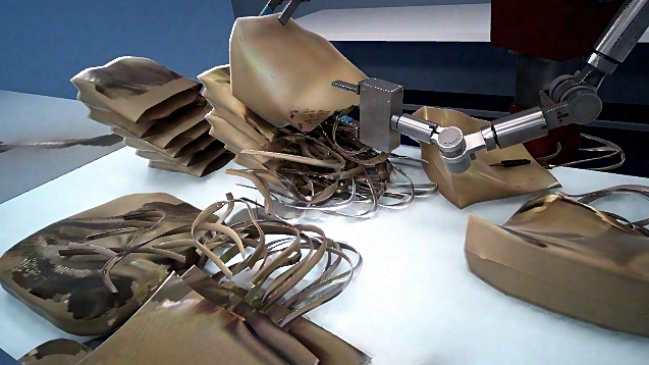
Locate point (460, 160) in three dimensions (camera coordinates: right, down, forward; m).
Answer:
(0.272, -0.044, 0.995)

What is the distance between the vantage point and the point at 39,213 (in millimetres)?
1435

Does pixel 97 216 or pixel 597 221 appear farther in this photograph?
pixel 97 216

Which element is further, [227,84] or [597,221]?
[227,84]

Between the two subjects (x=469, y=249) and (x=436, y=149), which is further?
(x=436, y=149)

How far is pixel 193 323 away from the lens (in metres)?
0.791

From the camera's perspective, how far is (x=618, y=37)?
0.895 m

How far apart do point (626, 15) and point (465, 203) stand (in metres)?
0.483

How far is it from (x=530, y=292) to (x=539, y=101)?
0.625 metres

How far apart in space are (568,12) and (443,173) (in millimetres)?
442

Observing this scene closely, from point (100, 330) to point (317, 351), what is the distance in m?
0.412

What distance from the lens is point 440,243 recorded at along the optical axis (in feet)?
3.434

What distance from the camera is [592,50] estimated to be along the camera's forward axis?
115.3cm

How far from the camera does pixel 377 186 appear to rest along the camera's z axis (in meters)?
1.309

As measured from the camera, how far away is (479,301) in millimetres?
877

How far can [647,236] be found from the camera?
35.28 inches

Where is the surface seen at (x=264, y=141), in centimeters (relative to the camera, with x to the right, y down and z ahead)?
(-14.8, -10.2, 122.0)

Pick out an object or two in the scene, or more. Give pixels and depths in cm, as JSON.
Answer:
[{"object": "tan tote bag", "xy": [277, 53], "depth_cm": 114.1}]
